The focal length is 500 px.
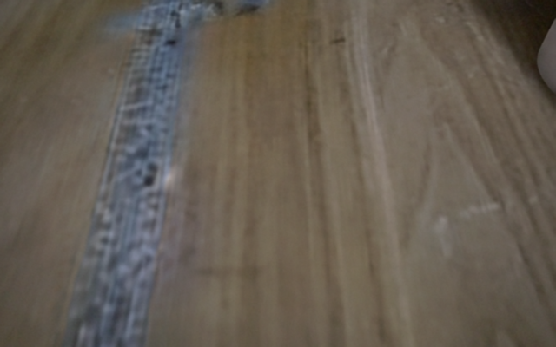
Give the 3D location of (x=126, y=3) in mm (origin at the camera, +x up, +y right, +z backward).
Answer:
(72, -64, -212)

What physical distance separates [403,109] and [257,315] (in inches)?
3.45

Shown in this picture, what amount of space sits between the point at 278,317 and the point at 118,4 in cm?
15.2

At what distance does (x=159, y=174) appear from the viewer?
0.157m

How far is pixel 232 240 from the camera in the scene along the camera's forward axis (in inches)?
5.60

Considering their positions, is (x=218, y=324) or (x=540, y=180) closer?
(x=218, y=324)

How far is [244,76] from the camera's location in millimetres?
184

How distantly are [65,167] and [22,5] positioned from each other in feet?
0.315

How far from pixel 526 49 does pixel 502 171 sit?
0.064 m

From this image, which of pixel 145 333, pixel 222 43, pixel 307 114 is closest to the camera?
pixel 145 333

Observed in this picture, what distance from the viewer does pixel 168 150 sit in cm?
16.3

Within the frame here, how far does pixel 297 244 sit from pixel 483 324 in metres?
0.052

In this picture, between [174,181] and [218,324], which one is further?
[174,181]

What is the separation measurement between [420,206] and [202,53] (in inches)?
3.94

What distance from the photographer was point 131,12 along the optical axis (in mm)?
208

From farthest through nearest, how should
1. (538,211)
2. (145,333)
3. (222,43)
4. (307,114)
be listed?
(222,43) > (307,114) > (538,211) > (145,333)

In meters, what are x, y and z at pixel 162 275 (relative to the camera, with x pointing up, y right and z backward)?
(-0.028, -0.031, -0.136)

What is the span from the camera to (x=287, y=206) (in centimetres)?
14.9

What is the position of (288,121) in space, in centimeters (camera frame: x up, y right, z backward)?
(1.8, 0.4, -17.0)

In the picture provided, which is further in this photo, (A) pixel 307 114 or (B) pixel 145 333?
(A) pixel 307 114

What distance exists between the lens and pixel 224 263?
13.8cm

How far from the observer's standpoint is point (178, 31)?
200mm

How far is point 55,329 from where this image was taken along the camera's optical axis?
0.127m
